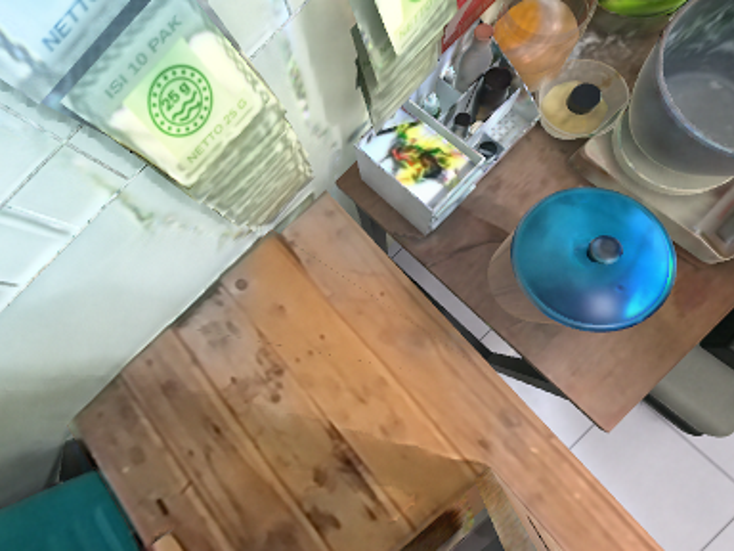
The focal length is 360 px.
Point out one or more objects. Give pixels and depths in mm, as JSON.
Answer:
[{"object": "dark cylindrical bottle", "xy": [497, 92], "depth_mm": 474}, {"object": "white organiser box", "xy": [469, 171], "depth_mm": 451}]

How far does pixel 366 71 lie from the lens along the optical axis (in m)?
0.304

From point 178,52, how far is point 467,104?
427 mm

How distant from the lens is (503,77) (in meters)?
0.471

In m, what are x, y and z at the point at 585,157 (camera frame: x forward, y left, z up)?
(0.492, -0.281, 0.154)

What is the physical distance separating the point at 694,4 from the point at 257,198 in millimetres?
485

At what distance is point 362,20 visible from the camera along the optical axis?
255mm

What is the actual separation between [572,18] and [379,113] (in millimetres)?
335

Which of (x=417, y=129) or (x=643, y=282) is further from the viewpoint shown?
(x=417, y=129)

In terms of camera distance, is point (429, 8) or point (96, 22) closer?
point (96, 22)

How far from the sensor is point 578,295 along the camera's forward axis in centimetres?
35.0

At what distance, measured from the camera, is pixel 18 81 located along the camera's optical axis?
15.1cm

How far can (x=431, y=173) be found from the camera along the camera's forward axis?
1.477 feet

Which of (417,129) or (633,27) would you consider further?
(633,27)

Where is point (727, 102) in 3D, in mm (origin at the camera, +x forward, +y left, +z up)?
(466, -426, 207)

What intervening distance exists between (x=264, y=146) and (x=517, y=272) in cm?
26.4

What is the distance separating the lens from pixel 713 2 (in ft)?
1.340

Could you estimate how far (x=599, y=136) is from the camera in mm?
495
